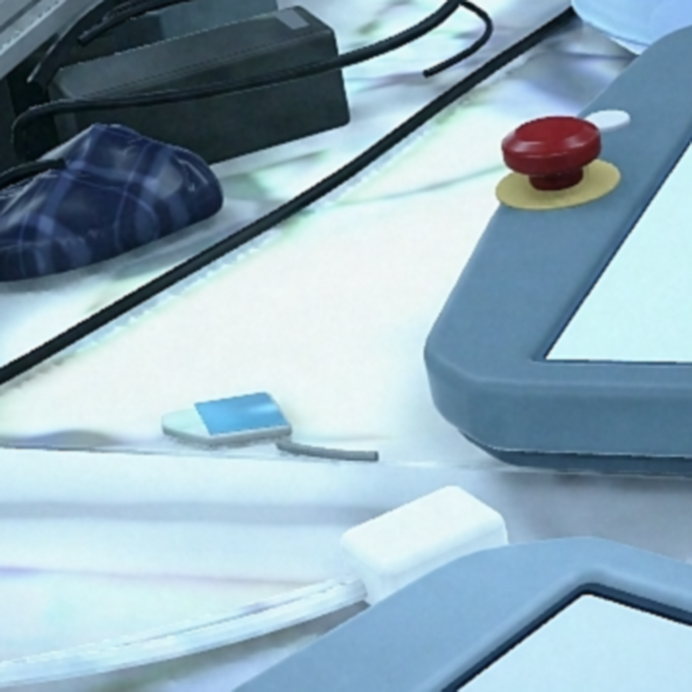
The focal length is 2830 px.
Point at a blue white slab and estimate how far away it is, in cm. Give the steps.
Position in the image: (259, 416)
Endpoints: (163, 429), (283, 412)
Apparent size = sqrt((283 - 163)^2 + (429 - 412)^2) = 121 px
True size: about 3.9 cm
Depth = focal length * true size / apparent size = 2830 * 3.9 / 121 = 91.2 cm
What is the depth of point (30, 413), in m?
0.931
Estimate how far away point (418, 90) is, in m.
1.149
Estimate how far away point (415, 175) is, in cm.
106.5
